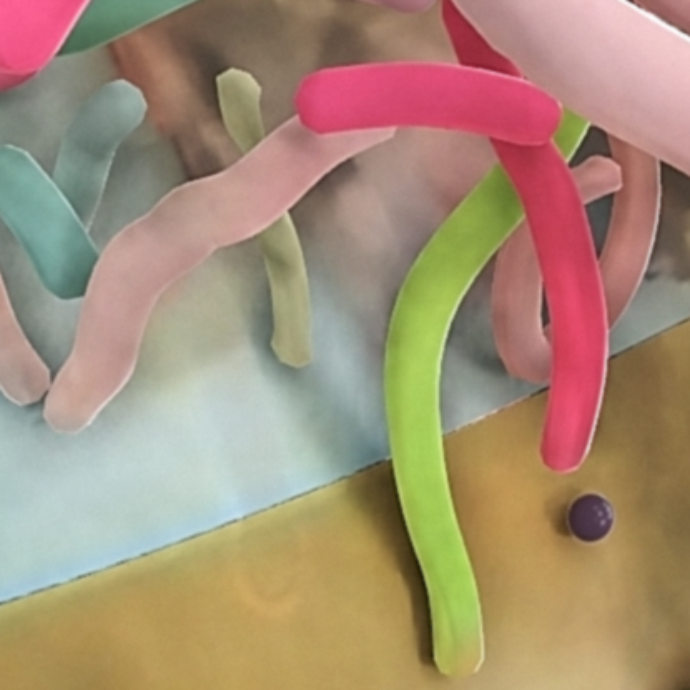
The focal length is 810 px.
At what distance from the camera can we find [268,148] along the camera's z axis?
0.248 feet

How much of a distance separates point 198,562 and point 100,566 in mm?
13

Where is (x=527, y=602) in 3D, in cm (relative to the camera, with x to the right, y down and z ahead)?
(2.8, 3.8, 11.4)

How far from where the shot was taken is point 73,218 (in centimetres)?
7.8

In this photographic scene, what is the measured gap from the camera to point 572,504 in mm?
115

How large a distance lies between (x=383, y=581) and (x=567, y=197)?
0.192 ft

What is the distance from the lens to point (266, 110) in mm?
118

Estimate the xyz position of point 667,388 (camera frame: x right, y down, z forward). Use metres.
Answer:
(0.053, 0.007, 0.126)

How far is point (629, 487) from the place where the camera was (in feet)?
0.398

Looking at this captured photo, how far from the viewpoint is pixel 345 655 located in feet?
0.351

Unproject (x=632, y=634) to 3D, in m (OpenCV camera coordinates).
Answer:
(0.047, 0.045, 0.117)

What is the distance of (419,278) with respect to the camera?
0.091 metres

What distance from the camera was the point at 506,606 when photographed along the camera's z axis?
4.47 inches

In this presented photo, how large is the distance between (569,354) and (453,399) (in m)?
0.032

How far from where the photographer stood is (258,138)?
0.096 metres

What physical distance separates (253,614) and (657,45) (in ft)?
0.295
